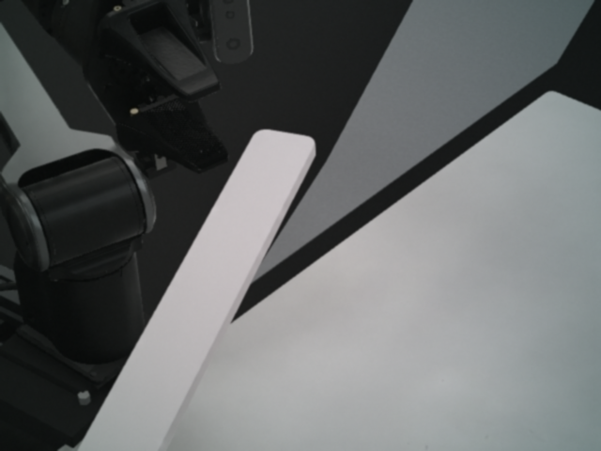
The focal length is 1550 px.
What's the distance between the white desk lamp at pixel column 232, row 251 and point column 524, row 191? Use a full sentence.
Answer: The real-world distance between the white desk lamp at pixel column 232, row 251 and point column 524, row 191 is approximately 2.1 feet.
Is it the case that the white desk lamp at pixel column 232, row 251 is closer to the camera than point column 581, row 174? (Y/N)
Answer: Y
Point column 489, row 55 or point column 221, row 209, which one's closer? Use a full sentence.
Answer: Between point column 221, row 209 and point column 489, row 55, the lens is nearest to point column 221, row 209.
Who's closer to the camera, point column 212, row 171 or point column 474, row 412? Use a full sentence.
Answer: Of point column 212, row 171 and point column 474, row 412, the shallower in depth is point column 474, row 412.
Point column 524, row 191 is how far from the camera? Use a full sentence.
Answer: The estimated depth of point column 524, row 191 from the camera is 4.6 feet.
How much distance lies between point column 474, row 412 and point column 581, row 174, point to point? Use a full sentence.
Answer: The real-world distance between point column 474, row 412 and point column 581, row 174 is approximately 1.1 feet.
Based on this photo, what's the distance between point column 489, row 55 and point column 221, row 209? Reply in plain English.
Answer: Straight-line distance, point column 489, row 55 to point column 221, row 209: 3.0 feet.
